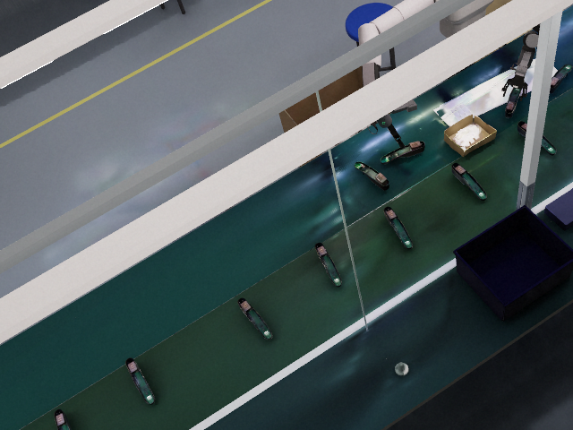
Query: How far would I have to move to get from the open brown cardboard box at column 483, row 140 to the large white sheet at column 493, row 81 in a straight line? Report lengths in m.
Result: 0.40 metres
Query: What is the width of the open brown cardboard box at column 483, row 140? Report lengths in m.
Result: Probably around 0.19 metres.
